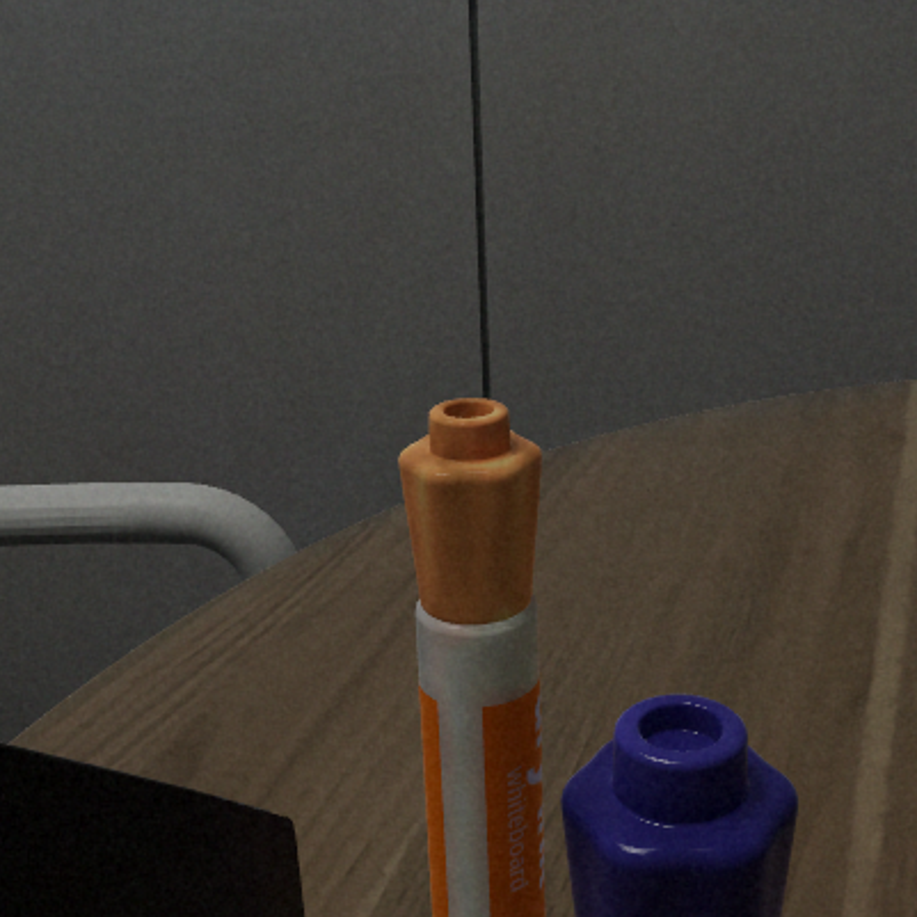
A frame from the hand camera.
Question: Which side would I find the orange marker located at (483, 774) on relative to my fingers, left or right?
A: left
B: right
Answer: A

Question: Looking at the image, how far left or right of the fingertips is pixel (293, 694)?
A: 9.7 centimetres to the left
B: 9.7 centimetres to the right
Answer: A

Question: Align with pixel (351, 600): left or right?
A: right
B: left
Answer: B

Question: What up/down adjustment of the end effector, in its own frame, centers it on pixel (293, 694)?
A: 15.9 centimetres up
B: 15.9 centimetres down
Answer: B

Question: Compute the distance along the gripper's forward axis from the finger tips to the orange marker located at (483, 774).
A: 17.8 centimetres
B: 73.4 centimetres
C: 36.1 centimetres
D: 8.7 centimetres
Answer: D

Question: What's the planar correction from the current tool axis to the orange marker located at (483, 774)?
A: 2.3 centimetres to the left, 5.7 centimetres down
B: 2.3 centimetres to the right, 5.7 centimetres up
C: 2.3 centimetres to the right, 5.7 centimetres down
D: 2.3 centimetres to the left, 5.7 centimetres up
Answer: A

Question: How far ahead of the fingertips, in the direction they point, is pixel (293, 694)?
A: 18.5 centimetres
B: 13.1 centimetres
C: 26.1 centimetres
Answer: C

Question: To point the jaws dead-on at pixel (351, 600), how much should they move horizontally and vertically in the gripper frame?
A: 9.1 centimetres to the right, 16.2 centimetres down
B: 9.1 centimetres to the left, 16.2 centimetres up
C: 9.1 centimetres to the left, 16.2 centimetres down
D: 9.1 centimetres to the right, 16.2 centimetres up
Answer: C

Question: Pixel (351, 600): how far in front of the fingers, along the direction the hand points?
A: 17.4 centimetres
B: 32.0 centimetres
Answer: B

